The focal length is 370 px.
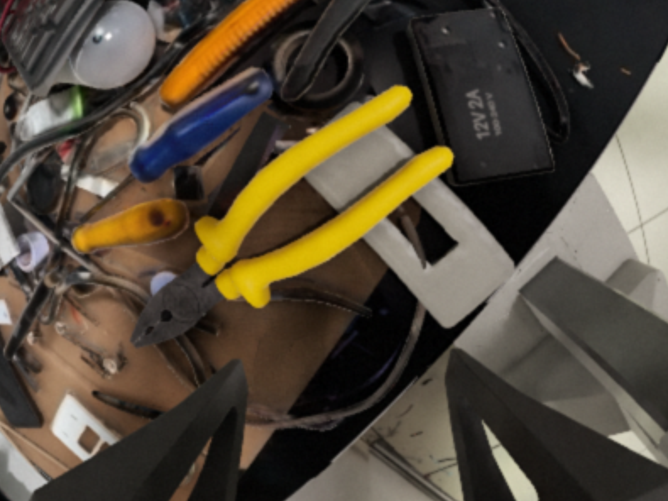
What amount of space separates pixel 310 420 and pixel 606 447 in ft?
0.68

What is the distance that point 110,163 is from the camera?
0.21m

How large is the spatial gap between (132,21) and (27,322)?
0.24 metres

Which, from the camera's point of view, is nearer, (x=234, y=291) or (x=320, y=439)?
(x=234, y=291)

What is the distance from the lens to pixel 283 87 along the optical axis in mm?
176

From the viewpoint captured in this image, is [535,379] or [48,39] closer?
[48,39]

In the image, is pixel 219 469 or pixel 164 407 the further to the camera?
pixel 164 407

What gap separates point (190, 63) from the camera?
17.0 cm

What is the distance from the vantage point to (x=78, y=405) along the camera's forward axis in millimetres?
249

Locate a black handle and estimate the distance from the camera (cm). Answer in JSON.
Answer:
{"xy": [301, 71], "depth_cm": 17.0}

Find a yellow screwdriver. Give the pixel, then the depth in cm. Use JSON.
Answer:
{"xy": [151, 220], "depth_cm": 19.1}

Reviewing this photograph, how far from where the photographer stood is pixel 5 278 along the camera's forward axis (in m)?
0.24

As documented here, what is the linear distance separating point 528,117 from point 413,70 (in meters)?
0.07

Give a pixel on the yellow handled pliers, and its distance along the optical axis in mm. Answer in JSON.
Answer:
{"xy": [257, 271], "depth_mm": 188}

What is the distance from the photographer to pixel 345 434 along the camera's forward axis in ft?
0.79

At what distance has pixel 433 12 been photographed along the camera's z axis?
0.586 ft

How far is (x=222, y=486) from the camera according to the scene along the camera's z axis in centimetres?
8.4

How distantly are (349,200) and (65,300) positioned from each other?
230 mm

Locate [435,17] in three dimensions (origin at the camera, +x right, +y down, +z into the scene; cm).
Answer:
(5.1, -12.0, 16.0)

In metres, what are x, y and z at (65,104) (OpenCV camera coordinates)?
(-0.174, -0.097, 0.184)
